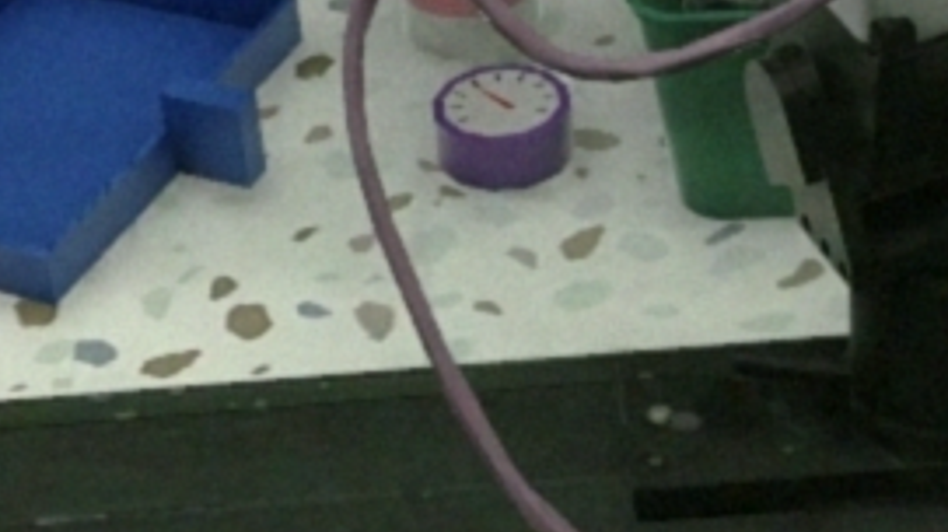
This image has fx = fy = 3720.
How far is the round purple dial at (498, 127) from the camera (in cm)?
122.2
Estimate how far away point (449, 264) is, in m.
1.203
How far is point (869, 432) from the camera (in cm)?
108.5
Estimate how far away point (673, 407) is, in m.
1.110
